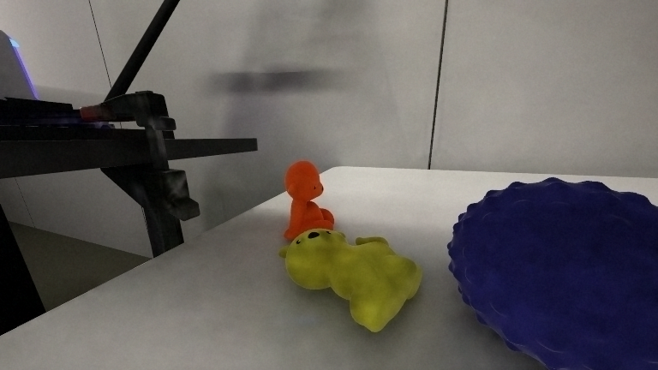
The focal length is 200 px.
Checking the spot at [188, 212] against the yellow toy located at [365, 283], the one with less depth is the yellow toy located at [365, 283].
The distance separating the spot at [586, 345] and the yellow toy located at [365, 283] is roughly 76 millimeters.
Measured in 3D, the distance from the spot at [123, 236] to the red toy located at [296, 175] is 1748 millimeters.
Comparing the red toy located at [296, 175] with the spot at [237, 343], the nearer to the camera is the spot at [237, 343].
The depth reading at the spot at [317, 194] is 218 millimeters.
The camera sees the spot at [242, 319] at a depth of 117 millimeters.
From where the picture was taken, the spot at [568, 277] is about 66 millimeters away.
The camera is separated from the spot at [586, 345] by 65 millimeters.
